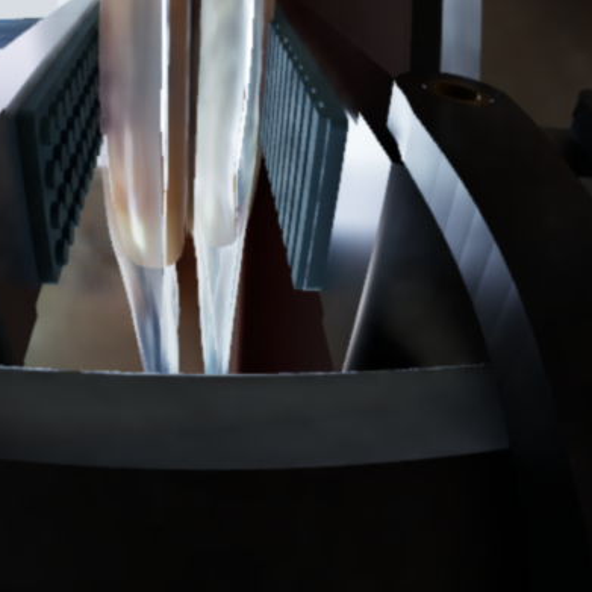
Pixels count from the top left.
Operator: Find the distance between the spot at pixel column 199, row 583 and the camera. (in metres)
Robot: about 0.018 metres
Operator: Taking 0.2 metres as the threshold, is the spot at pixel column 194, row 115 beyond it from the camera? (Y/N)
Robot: N
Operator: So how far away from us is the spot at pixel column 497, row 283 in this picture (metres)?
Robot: about 0.028 metres
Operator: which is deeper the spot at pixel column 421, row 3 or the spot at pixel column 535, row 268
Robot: the spot at pixel column 421, row 3
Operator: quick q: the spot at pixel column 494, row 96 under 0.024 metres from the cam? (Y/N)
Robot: N
